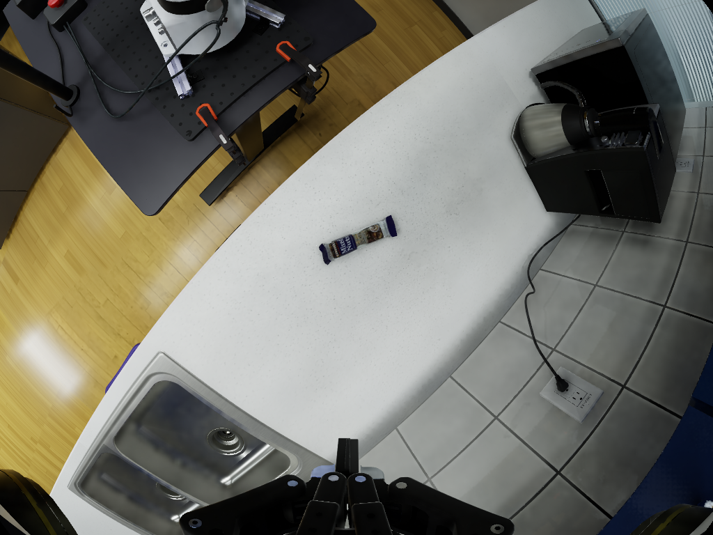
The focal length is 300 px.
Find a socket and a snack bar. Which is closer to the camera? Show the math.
Socket: pixel (585, 393), depth ≈ 42.9 cm
Snack bar: pixel (349, 241), depth ≈ 58.0 cm
Compare the depths: 42.9 < 58.0
Closer to the camera: socket
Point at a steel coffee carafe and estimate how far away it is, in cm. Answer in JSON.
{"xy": [539, 132], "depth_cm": 59.3}
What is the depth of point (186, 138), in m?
0.430
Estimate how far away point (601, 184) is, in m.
0.508
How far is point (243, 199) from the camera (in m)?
1.318
